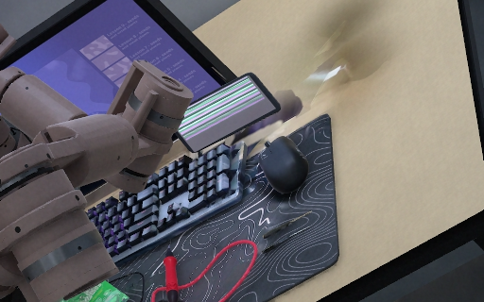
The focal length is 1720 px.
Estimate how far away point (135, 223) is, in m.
2.55
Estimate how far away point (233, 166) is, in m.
2.48
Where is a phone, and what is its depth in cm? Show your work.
Position in the image: (228, 103)
Opposite edges: (213, 90), (235, 133)
Apparent span = sqrt((235 - 213)^2 + (133 - 90)^2) = 48 px
True span: about 7.0 cm
Depth = focal length * true span / apparent span = 1720 * 7.0 / 48 = 250.8 cm
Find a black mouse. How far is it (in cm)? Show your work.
Position in the image: (282, 174)
Opposite edges: (265, 178), (299, 151)
Apparent span = sqrt((299 - 265)^2 + (178 - 151)^2) = 43 px
True span: about 6.1 cm
Depth = focal length * true span / apparent span = 1720 * 6.1 / 43 = 244.0 cm
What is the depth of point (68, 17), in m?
2.45
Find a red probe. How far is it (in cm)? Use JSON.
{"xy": [170, 285], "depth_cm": 240.5}
